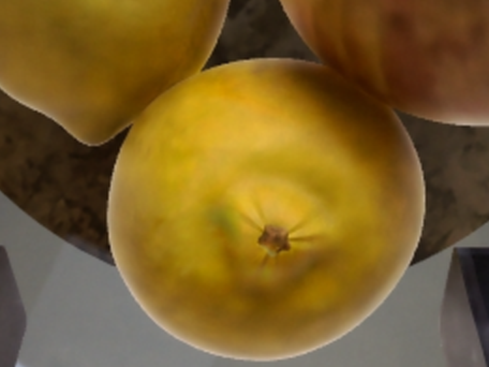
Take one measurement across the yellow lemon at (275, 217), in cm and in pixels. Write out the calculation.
Physical span ≈ 5.8 cm
Edge pixels: (131, 125), (391, 291)
Span in pixels = sqrt((391 - 131)^2 + (291 - 125)^2) = 308 px
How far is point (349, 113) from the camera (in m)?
0.142
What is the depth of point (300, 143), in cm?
13.4
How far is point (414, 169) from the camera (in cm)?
15.0
